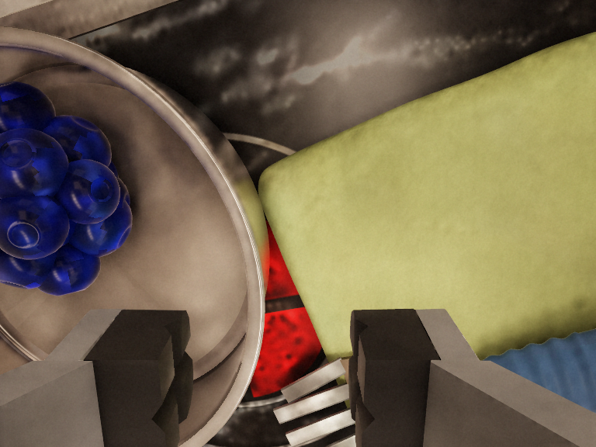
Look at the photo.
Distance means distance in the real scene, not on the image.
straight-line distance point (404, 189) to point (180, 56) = 60 mm
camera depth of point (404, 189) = 107 mm
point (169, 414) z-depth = 67 mm
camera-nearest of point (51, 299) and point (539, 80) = point (539, 80)
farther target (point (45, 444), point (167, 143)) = point (167, 143)
